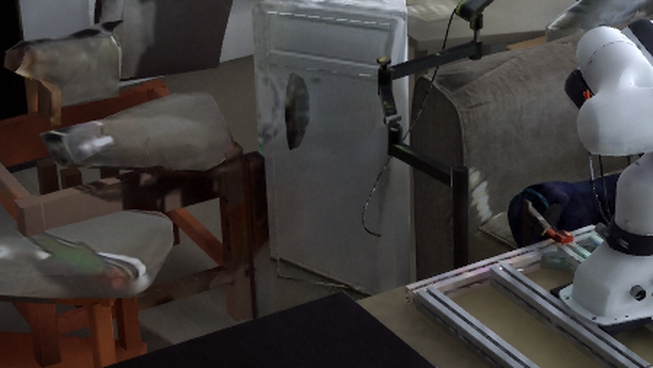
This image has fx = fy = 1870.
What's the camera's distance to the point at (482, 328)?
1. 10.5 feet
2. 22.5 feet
1. 10.5 feet
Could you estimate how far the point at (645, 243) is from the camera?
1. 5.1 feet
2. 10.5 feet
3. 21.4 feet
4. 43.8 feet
2. 10.5 feet
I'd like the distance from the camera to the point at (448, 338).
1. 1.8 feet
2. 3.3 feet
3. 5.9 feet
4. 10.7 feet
4. 10.7 feet
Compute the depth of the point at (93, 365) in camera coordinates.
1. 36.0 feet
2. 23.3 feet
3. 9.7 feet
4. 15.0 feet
4. 15.0 feet
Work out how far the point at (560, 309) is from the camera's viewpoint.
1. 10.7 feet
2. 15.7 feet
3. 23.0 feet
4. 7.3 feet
1. 10.7 feet
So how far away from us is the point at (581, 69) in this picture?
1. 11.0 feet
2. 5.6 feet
1. 11.0 feet
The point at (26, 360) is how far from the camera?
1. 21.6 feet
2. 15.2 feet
2. 15.2 feet
